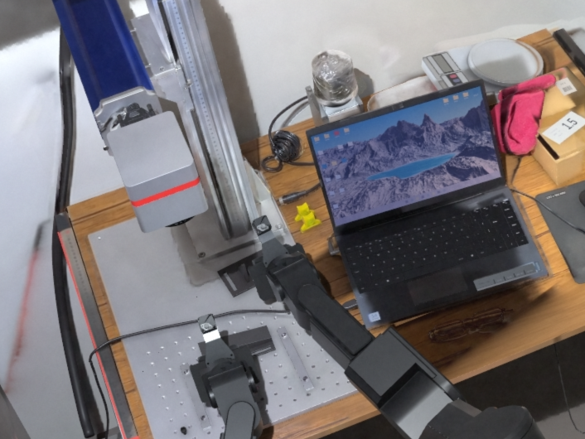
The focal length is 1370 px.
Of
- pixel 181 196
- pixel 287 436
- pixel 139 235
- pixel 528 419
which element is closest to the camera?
pixel 528 419

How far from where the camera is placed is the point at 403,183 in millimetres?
2447

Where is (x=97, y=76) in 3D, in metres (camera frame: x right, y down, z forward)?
(-0.288, -0.211, 2.017)

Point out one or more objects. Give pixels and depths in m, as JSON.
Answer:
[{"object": "silver metal strip", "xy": [298, 366], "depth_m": 2.283}, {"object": "laptop", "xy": [394, 183], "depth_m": 2.445}, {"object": "pink cloth", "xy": [518, 125], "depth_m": 2.467}, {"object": "silver column", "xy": [246, 200], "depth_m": 2.435}]

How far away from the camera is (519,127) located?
2.467 m

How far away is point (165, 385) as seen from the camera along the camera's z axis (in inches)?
90.84

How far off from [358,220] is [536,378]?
863 millimetres

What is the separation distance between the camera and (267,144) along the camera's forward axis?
268.0 cm

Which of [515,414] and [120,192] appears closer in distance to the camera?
[515,414]

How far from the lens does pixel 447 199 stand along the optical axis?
2.467 metres

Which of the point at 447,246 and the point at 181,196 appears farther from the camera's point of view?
the point at 447,246

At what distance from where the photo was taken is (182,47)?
2160mm

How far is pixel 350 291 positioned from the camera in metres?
2.395

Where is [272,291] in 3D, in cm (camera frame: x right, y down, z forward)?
(-3.5, 12.3, 234.2)

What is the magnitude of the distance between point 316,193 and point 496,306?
1.439ft

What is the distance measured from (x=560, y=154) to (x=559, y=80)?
19.1 cm

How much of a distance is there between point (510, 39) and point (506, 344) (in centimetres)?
70.5

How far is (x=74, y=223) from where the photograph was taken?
262.3 cm
